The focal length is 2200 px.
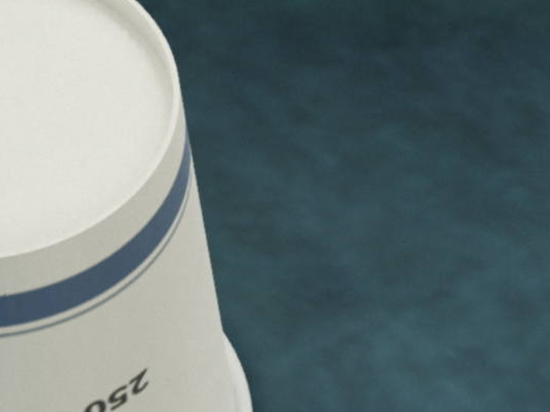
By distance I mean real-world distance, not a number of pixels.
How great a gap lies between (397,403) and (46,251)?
0.105m

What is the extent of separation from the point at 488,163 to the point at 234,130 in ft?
0.151

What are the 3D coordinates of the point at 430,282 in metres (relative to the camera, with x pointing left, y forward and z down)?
(-0.027, 0.378, 0.013)

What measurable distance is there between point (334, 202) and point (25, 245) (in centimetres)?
11.7

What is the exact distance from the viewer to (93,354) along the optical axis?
0.962ft

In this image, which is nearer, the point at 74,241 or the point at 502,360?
the point at 74,241

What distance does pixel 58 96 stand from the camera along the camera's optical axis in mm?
295

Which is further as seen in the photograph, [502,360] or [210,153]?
[210,153]

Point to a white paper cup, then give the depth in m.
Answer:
(64,266), 0.278 m

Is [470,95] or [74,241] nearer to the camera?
[74,241]

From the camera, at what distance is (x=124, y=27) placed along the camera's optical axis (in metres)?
0.303

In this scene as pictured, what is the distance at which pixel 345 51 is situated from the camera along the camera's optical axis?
1.346 ft

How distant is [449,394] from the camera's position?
0.364m

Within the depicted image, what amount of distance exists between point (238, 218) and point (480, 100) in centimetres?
5.2

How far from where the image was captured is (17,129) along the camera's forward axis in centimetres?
29.1

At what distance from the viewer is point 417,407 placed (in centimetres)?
36.2

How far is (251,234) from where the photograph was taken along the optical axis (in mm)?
384

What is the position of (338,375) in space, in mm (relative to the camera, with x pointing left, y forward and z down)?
(-11, 366, 28)
